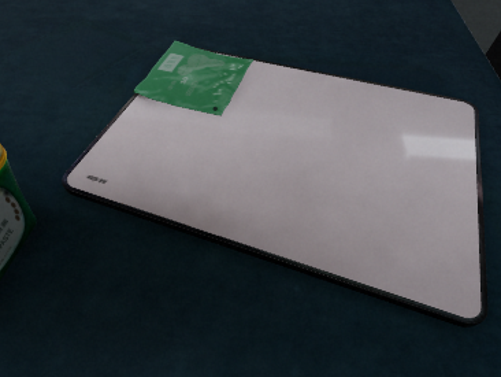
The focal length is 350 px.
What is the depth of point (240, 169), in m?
0.27
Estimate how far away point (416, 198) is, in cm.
25.0
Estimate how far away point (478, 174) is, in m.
0.26
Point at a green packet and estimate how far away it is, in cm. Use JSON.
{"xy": [173, 81], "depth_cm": 32.6}
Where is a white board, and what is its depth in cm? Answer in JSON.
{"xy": [394, 158], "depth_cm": 27.3}
